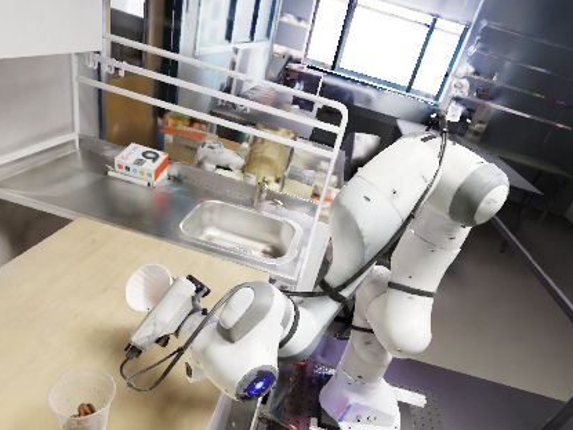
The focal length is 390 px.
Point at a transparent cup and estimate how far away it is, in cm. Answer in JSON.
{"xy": [95, 382], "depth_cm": 68.8}
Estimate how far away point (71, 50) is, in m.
1.125
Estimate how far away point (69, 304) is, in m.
0.955
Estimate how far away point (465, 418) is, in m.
1.185
